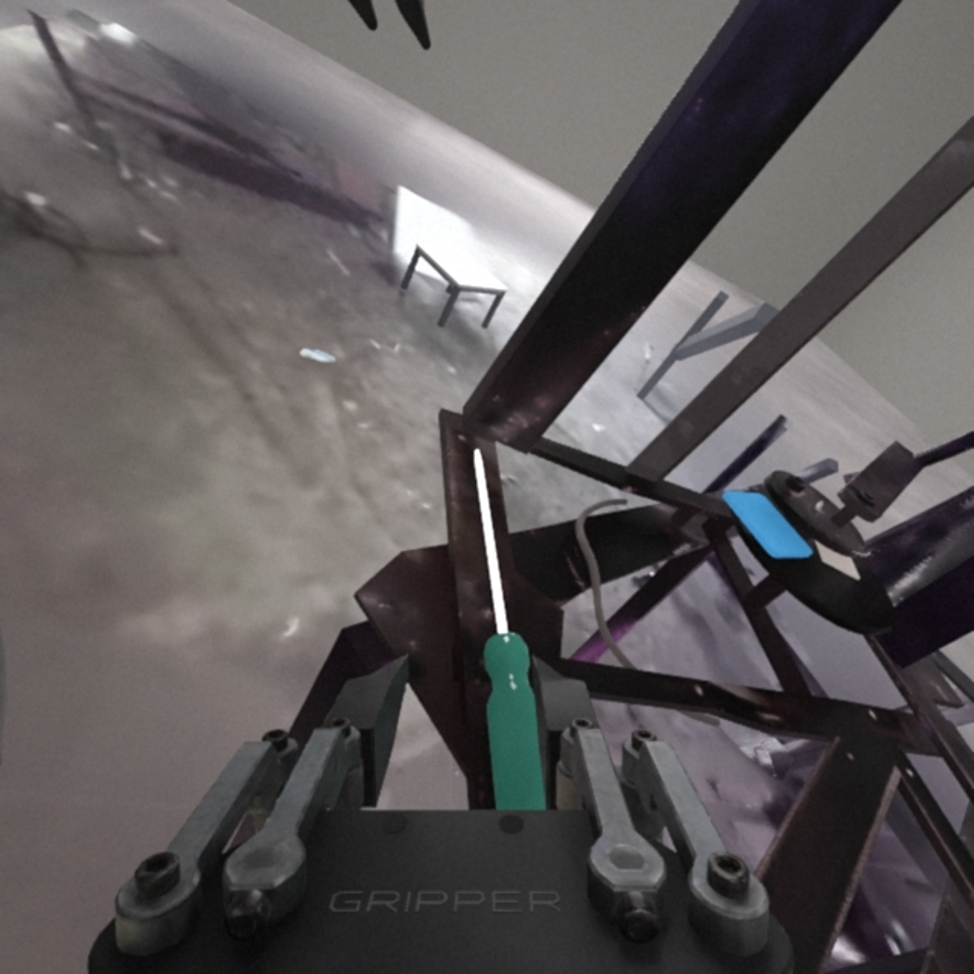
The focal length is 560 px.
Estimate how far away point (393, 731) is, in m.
0.160
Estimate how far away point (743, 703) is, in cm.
32.5
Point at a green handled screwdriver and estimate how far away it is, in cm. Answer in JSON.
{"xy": [515, 688], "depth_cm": 22.1}
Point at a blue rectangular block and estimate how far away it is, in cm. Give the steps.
Location: (763, 524)
Edges: (737, 491), (794, 556)
Size in the image = sqrt((794 - 737)**2 + (556 - 491)**2) = 86 px
Physical size ~ 5.6 cm
Depth = focal length * physical size / size in the image = 560 * 5.6 / 86 = 36.5 cm
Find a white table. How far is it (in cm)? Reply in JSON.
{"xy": [463, 273], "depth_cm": 182.5}
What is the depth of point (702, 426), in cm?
40.9
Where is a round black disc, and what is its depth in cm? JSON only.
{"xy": [830, 591], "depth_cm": 34.9}
